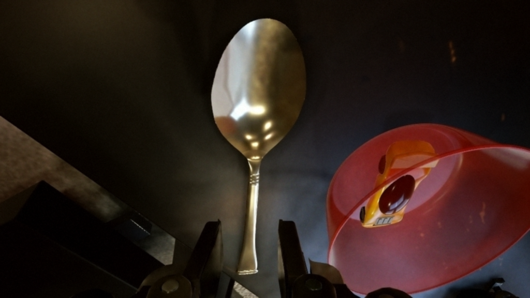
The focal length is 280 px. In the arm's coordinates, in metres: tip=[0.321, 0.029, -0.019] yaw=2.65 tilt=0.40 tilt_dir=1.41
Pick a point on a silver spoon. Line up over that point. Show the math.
Silver spoon: pixel (263, 114)
Going straight down, the gripper lands at: (241, 166)
Gap right in the image ≈ 0.013 m
Gap up in the image ≈ 0.035 m
Image right, in the arm's axes = (cos(yaw), sin(yaw)) = (cos(2.65), sin(2.65)) = (-0.882, 0.472)
Image up, in the arm's axes = (-sin(yaw), cos(yaw)) = (-0.472, -0.882)
Move = gap right × image right + gap up × image up = 0.013 × (-0.882, 0.472) + 0.035 × (-0.472, -0.882) = (-0.028, -0.025) m
Goal = tip + move = (0.321, 0.029) + (-0.028, -0.025) = (0.293, 0.004) m
Length of the move = √((-0.028)² + (-0.025)²) = 0.038 m
Lined up to begin with (within 0.02 m)? 0.038 ≥ 0.02, so no
